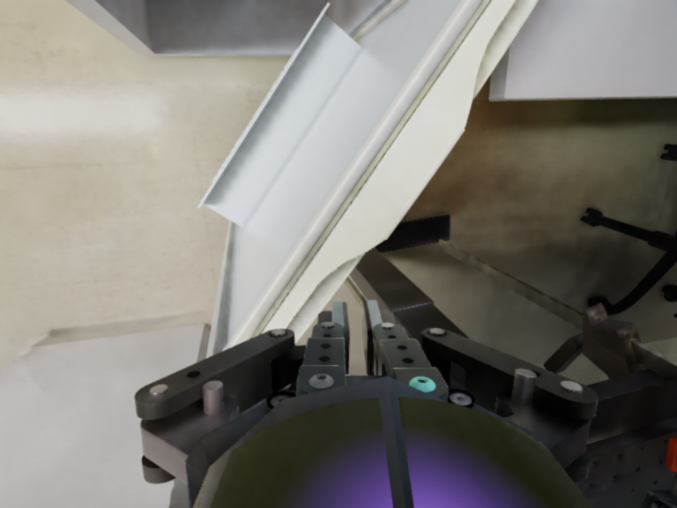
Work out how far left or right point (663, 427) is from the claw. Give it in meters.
0.284 m right
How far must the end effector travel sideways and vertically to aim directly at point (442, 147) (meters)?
0.066 m right, then 0.093 m up
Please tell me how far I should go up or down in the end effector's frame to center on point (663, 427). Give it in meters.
0.148 m down
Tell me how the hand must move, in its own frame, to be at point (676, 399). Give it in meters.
0.297 m right, then 0.123 m down, then 0.129 m forward
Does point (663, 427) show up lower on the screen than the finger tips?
yes
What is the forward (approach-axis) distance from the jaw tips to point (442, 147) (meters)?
0.095 m
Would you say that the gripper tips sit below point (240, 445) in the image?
no
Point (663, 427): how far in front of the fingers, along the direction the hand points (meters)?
0.124 m
